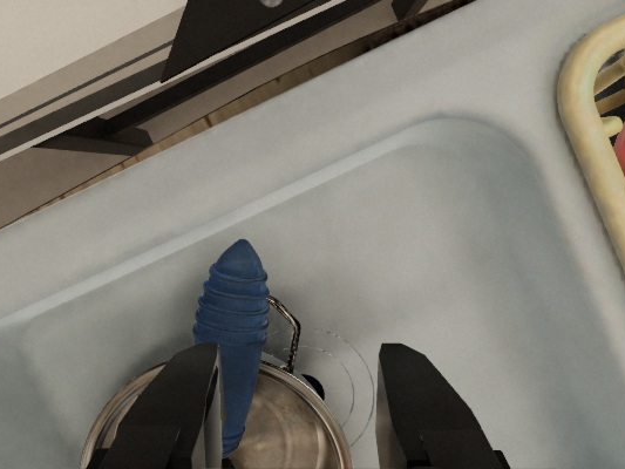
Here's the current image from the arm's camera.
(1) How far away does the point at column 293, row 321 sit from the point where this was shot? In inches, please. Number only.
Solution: 8.3
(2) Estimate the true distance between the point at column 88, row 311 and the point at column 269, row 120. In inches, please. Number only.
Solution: 4.8
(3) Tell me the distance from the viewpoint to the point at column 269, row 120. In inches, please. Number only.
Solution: 6.7
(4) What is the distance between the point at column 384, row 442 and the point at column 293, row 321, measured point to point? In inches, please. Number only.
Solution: 3.4
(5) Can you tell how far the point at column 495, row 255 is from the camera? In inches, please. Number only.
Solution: 9.0
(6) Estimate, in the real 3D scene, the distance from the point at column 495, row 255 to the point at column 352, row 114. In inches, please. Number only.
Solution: 3.7
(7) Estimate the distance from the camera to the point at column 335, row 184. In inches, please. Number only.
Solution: 9.1
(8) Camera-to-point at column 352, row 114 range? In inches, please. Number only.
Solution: 6.7
